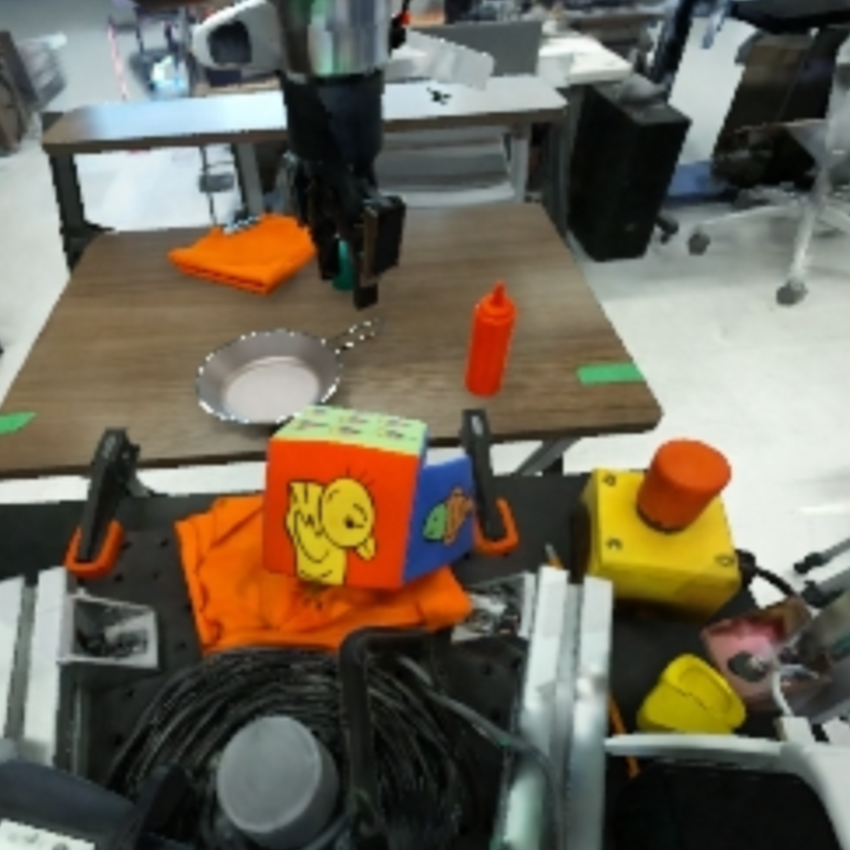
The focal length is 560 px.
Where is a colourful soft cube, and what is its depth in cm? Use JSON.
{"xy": [369, 519], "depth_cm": 28.4}
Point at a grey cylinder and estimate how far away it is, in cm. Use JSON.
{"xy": [278, 802], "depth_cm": 20.6}
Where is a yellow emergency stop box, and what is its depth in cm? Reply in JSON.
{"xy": [631, 536], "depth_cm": 31.8}
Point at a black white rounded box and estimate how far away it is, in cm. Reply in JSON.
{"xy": [750, 841], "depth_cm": 20.5}
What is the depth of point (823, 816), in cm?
20.9
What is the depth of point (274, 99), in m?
0.733
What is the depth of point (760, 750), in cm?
24.0
